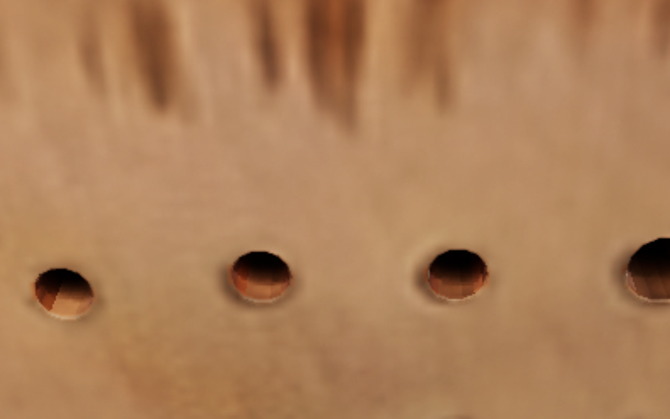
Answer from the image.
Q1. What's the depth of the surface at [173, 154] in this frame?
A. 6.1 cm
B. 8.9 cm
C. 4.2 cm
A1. A

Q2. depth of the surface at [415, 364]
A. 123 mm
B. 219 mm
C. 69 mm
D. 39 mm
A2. C

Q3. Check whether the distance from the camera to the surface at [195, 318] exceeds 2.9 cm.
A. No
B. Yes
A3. B

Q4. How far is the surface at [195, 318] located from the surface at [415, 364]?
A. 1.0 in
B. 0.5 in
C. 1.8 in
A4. B

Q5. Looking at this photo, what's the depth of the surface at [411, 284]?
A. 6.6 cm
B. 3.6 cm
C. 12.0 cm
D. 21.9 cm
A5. A

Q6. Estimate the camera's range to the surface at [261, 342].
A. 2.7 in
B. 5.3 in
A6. A

